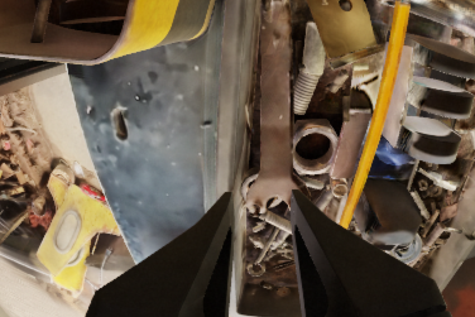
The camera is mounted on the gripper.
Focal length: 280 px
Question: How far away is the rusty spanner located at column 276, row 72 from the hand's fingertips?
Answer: 7.9 cm.

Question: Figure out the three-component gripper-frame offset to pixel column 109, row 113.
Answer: Left by 11.9 cm, up by 0.0 cm, forward by 9.6 cm.

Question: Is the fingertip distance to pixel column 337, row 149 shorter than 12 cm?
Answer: Yep.

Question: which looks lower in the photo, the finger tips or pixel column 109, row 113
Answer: The finger tips.

